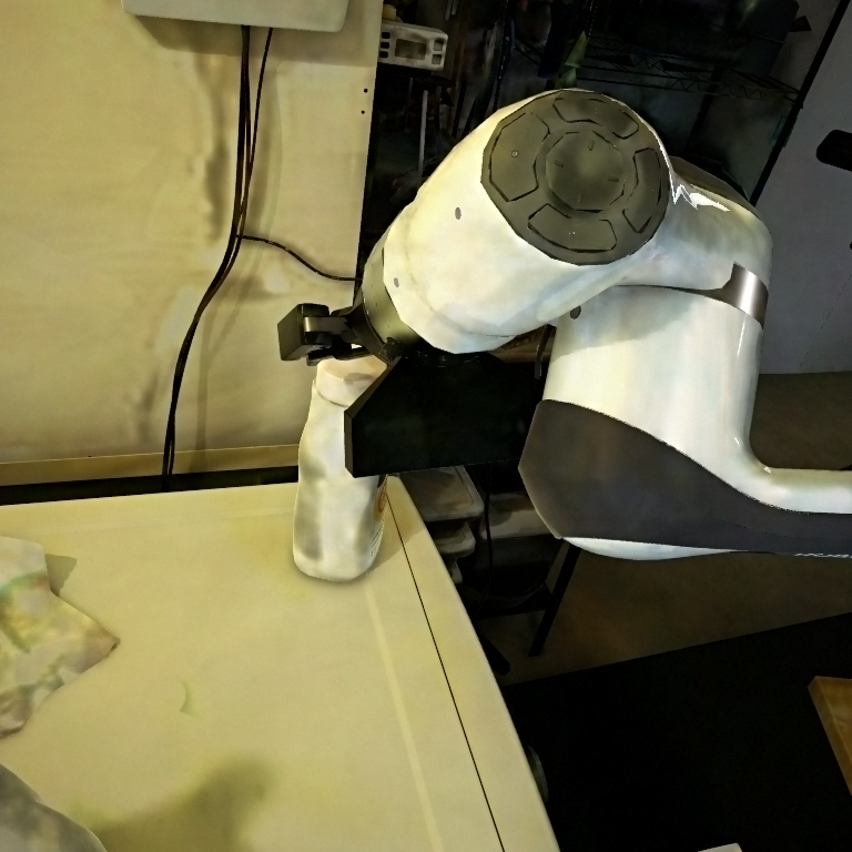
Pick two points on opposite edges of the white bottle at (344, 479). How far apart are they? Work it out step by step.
Actual span ~ 8.5 cm
Opposite edges: (298, 476), (386, 483)
Apparent span = sqrt((386 - 298)**2 + (483 - 476)**2) = 88 px
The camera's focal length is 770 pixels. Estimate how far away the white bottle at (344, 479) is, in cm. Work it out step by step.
Depth = focal length * actual span / apparent span = 770 * 8.5 / 88 = 74.4 cm
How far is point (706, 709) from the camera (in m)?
1.881
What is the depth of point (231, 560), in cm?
77.0
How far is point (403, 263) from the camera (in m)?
0.369
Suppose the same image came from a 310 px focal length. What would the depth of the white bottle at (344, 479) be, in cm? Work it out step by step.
Depth = focal length * actual span / apparent span = 310 * 8.5 / 88 = 29.9 cm
